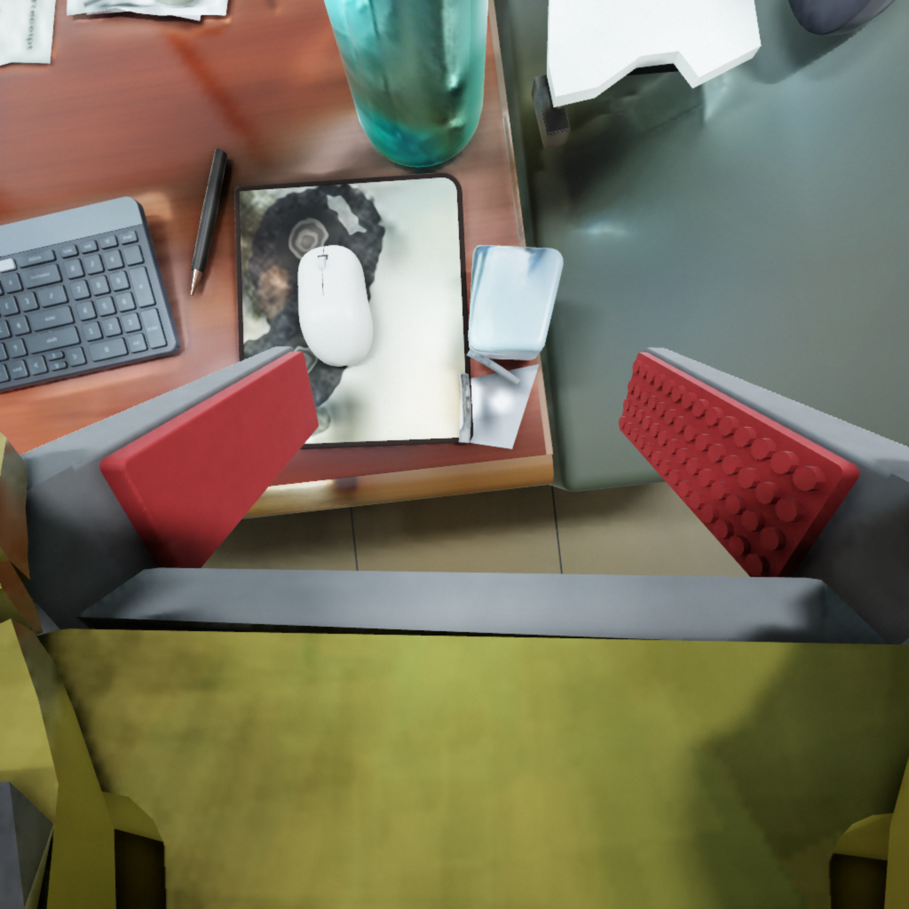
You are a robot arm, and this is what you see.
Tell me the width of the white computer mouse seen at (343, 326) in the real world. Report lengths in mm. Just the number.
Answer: 57
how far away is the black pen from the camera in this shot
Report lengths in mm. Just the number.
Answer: 316
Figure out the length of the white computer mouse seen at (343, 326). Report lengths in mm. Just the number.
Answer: 101
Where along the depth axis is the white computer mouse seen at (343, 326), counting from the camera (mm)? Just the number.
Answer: 288
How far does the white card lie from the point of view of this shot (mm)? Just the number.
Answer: 315
